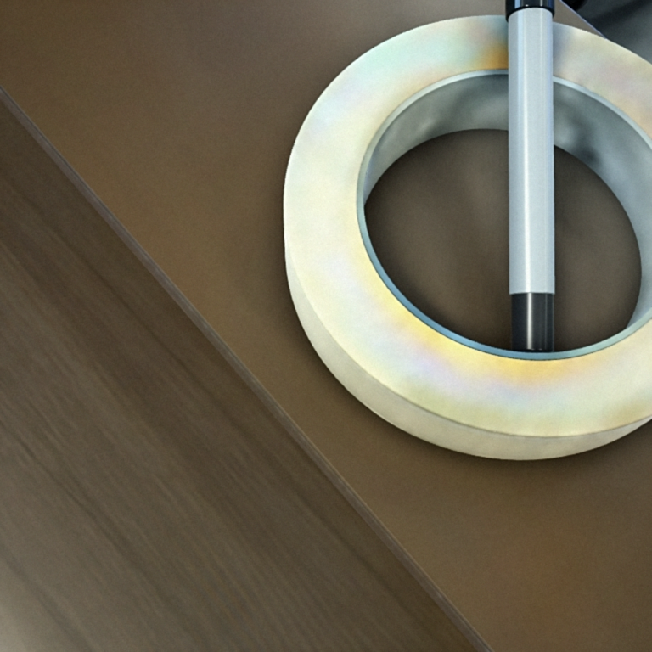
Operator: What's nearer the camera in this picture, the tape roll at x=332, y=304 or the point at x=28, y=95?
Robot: The tape roll at x=332, y=304.
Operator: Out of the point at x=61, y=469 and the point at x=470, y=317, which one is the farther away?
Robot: The point at x=61, y=469.
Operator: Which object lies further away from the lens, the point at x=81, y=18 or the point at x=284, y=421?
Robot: The point at x=81, y=18.
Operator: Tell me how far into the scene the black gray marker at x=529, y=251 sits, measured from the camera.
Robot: 193 millimeters.
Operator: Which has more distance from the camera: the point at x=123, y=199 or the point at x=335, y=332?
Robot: The point at x=123, y=199.
